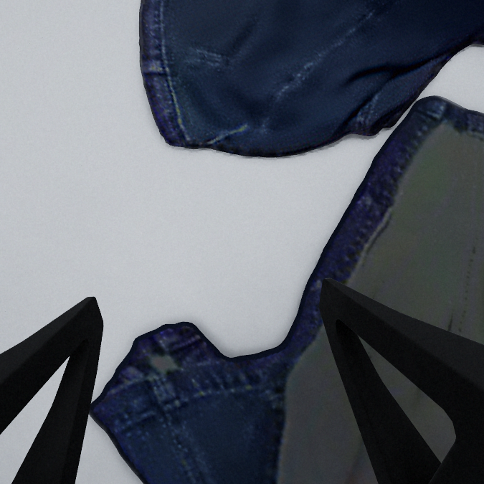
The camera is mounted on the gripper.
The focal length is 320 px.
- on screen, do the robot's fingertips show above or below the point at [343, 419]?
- above
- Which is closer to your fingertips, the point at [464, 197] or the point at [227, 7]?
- the point at [464, 197]
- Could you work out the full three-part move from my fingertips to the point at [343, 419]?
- right by 9.2 cm, then down by 13.5 cm, then forward by 3.0 cm
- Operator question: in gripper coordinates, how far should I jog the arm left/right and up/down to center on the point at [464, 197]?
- right by 20.9 cm, then down by 2.3 cm
